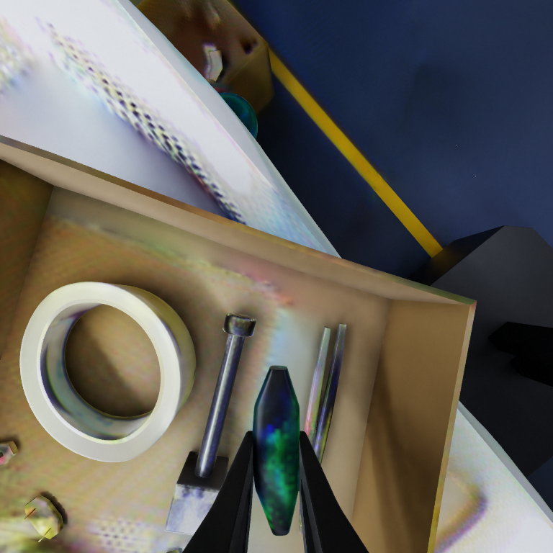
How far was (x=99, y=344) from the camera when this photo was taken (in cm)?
14.3

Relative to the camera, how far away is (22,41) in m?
0.197

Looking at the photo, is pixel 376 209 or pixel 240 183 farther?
pixel 376 209

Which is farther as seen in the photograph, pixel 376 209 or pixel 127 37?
pixel 376 209

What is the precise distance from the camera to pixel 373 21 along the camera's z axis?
101.8 centimetres

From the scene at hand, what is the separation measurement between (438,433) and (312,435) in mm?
77

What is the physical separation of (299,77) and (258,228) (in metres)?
1.245

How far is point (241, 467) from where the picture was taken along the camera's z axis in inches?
2.90

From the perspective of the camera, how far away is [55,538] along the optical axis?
0.137 metres

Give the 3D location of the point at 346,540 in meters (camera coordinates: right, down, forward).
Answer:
(0.017, 0.064, 0.052)

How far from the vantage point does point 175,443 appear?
0.145 m

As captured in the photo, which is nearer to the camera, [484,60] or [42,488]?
[42,488]

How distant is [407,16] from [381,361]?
1643mm

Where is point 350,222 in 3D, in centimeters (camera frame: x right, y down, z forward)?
(33.1, -24.1, 95.9)

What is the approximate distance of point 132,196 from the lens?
10.2 centimetres

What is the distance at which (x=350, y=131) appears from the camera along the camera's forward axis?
0.987 meters

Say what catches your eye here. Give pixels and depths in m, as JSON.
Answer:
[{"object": "small yellow-green block", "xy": [45, 514], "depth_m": 0.133}, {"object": "metal hammer", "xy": [189, 491], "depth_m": 0.119}, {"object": "dark green faceted spindle", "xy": [282, 399], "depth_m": 0.089}]

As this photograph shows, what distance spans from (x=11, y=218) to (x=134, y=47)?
0.606ft
